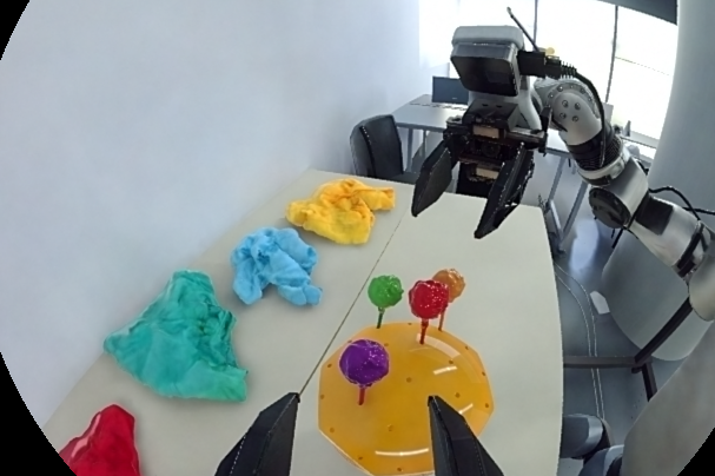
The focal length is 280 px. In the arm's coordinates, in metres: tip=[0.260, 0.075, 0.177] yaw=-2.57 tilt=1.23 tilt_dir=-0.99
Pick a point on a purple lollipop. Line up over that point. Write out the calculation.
Purple lollipop: at (369, 363)
Where the gripper would land: (372, 441)
Gap right in the image ≈ 0.000 m
Gap up in the image ≈ 0.028 m
Image right, in the arm's axes = (cos(yaw), sin(yaw)) = (cos(-2.57), sin(-2.57)) = (-0.841, -0.541)
Image up, in the arm's axes = (-sin(yaw), cos(yaw)) = (0.541, -0.841)
Move = gap right × image right + gap up × image up = 0.000 × (-0.841, -0.541) + 0.028 × (0.541, -0.841) = (0.015, -0.024) m
New position = tip + move = (0.260, 0.075) + (0.015, -0.024) = (0.275, 0.051) m
Length of the move = √(0.015² + (-0.024)²) = 0.028 m
Lined up already (within 0.02 m)? 0.028 ≥ 0.02, so no
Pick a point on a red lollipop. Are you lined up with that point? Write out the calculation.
Red lollipop: at (422, 305)
Where the gripper would land: (372, 441)
Gap right in the image ≈ 0.033 m
Gap up in the image ≈ 0.072 m
Image right, in the arm's axes = (cos(yaw), sin(yaw)) = (cos(-2.57), sin(-2.57)) = (-0.841, -0.541)
Image up, in the arm's axes = (-sin(yaw), cos(yaw)) = (0.541, -0.841)
Move = gap right × image right + gap up × image up = 0.033 × (-0.841, -0.541) + 0.072 × (0.541, -0.841) = (0.011, -0.078) m
New position = tip + move = (0.260, 0.075) + (0.011, -0.078) = (0.271, -0.003) m
Length of the move = √(0.011² + (-0.078)²) = 0.079 m
Lined up (within 0.02 m)? 0.079 ≥ 0.02, so no
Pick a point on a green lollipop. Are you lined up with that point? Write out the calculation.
Green lollipop: at (379, 291)
Where the gripper would land: (372, 441)
Gap right in the image ≈ 0.006 m
Gap up in the image ≈ 0.097 m
Image right, in the arm's axes = (cos(yaw), sin(yaw)) = (cos(-2.57), sin(-2.57)) = (-0.841, -0.541)
Image up, in the arm's axes = (-sin(yaw), cos(yaw)) = (0.541, -0.841)
Move = gap right × image right + gap up × image up = 0.006 × (-0.841, -0.541) + 0.097 × (0.541, -0.841) = (0.047, -0.085) m
New position = tip + move = (0.260, 0.075) + (0.047, -0.085) = (0.307, -0.010) m
Length of the move = √(0.047² + (-0.085)²) = 0.097 m
Lined up (within 0.02 m)? 0.097 ≥ 0.02, so no
